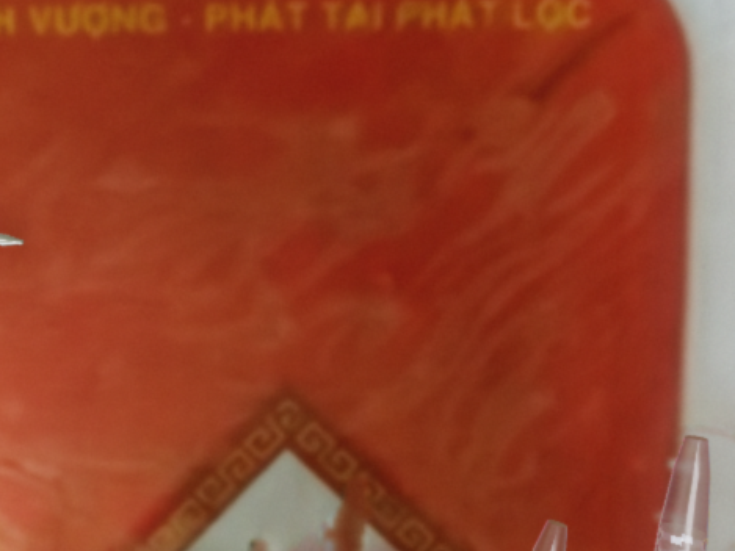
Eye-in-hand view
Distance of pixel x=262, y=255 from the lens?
About 126 millimeters.
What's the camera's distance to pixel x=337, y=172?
About 128 millimeters.
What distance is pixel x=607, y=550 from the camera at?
About 132 millimeters.
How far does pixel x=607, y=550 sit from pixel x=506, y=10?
About 104 millimeters.
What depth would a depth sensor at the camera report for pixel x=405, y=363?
About 128 millimeters.
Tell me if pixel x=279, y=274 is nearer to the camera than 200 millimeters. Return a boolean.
True
